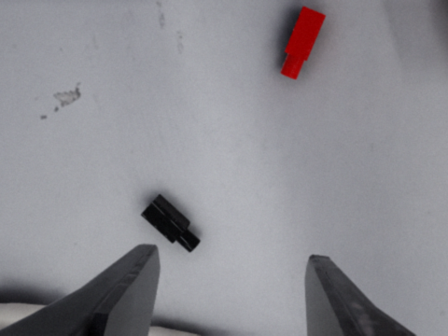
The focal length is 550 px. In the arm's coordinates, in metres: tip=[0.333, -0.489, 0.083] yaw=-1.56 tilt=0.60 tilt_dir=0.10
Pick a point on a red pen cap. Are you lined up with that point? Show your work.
Red pen cap: at (293, 61)
Going straight down, the gripper lands at: (258, 144)
Gap right in the picture ≈ 0.014 m
Gap up in the picture ≈ 0.044 m
Picture right, in the arm's axes = (cos(yaw), sin(yaw)) = (cos(-1.56), sin(-1.56)) = (0.011, -1.000)
Picture up, in the arm's axes = (-sin(yaw), cos(yaw)) = (1.000, 0.011)
Move = gap right × picture right + gap up × picture up = 0.014 × (0.011, -1.000) + 0.044 × (1.000, 0.011) = (0.044, -0.014) m
Goal = tip + move = (0.333, -0.489) + (0.044, -0.014) = (0.377, -0.503) m
Length of the move = √(0.044² + (-0.014)²) = 0.046 m
Lined up (within 0.02 m)? 0.046 ≥ 0.02, so no
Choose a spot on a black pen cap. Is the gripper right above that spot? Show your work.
Black pen cap: at (165, 223)
Going straight down, the gripper lands at: (258, 144)
Gap right in the picture ≈ -0.046 m
Gap up in the picture ≈ -0.044 m
Picture right, in the arm's axes = (cos(yaw), sin(yaw)) = (cos(-1.56), sin(-1.56)) = (0.011, -1.000)
Picture up, in the arm's axes = (-sin(yaw), cos(yaw)) = (1.000, 0.011)
Move = gap right × picture right + gap up × picture up = -0.046 × (0.011, -1.000) + (-0.044) × (1.000, 0.011) = (-0.045, 0.046) m
Goal = tip + move = (0.333, -0.489) + (-0.045, 0.046) = (0.288, -0.443) m
Length of the move = √((-0.045)² + 0.046²) = 0.064 m
Lined up (within 0.02 m)? 0.064 ≥ 0.02, so no
